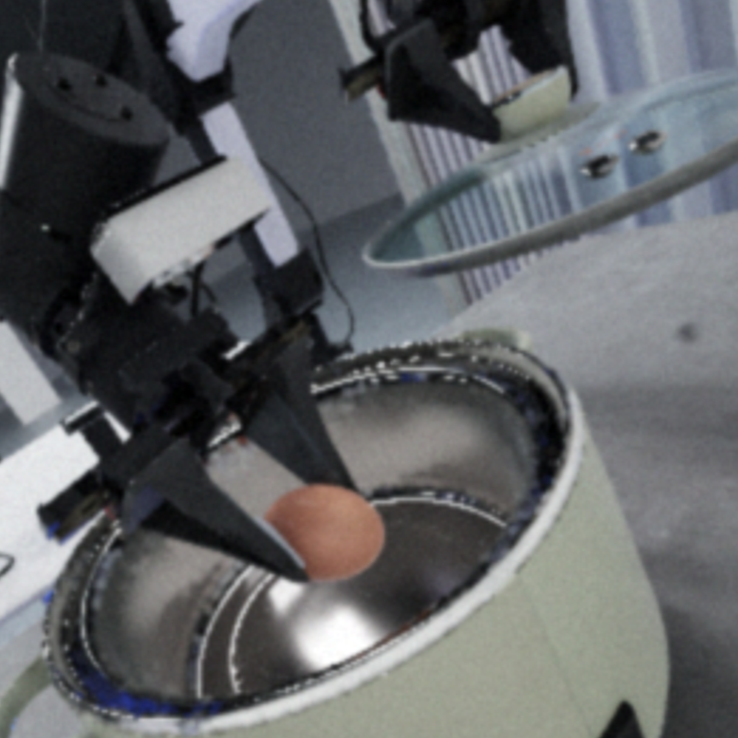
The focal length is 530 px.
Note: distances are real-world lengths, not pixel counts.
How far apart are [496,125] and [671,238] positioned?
1.281 feet

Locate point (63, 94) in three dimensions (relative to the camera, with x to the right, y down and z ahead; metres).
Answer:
(-0.114, -0.095, 0.178)

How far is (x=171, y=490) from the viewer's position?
177 millimetres

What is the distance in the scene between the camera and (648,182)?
11.23 inches

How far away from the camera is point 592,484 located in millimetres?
177

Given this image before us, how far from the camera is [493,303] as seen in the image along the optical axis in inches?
28.58

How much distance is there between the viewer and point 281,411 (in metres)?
0.240

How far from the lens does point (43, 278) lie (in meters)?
0.197

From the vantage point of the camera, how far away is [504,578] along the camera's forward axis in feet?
0.452

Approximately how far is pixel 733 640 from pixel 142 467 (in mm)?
250

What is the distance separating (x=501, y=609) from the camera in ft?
0.449

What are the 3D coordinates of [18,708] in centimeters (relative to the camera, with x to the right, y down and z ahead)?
(-14.8, 14.2, 16.6)

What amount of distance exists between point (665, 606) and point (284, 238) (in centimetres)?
54.1

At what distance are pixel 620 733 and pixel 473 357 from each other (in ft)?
0.525
